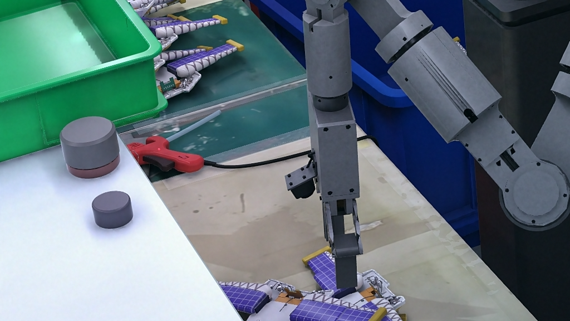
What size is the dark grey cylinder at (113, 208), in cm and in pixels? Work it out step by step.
Actual span ≈ 3.9 cm
Edge pixels: (93, 213), (131, 205)
Span in pixels = sqrt((131 - 93)^2 + (213 - 205)^2) = 39 px
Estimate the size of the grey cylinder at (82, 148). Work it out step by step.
Actual span ≈ 5.9 cm
Edge pixels: (63, 153), (117, 142)
Span in pixels = sqrt((117 - 63)^2 + (153 - 142)^2) = 55 px
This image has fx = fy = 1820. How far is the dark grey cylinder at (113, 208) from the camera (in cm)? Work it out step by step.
Distance from the camera = focal length * actual span / span in pixels = 1820 * 3.9 / 39 = 182.0 cm
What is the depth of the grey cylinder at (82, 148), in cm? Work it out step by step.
Distance from the camera = focal length * actual span / span in pixels = 1820 * 5.9 / 55 = 195.2 cm
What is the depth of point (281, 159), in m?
2.62
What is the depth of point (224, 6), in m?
3.07
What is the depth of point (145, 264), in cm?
179.3
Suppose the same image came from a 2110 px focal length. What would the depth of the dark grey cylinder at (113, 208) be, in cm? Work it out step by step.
Distance from the camera = focal length * actual span / span in pixels = 2110 * 3.9 / 39 = 211.0 cm
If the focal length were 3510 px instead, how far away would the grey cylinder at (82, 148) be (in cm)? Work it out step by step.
Distance from the camera = focal length * actual span / span in pixels = 3510 * 5.9 / 55 = 376.5 cm
